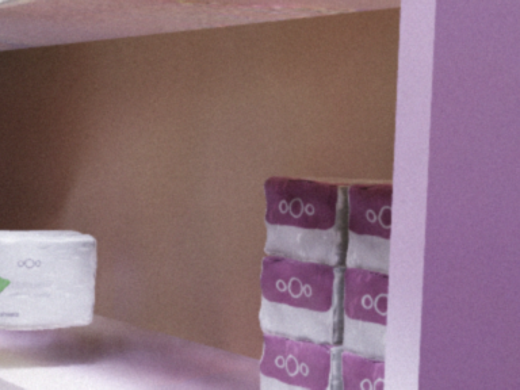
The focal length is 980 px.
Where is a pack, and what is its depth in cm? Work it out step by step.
Position in the image: (60, 275)
Endpoints: (31, 231), (31, 329)
Apparent size = 329 - 231 = 98 px
Actual size ≈ 8.2 cm
Distance = focal length × actual size / apparent size = 980 × 8.2 / 98 = 82.0 cm
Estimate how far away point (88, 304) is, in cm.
83.6
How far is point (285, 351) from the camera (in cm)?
72.7
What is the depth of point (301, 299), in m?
0.714
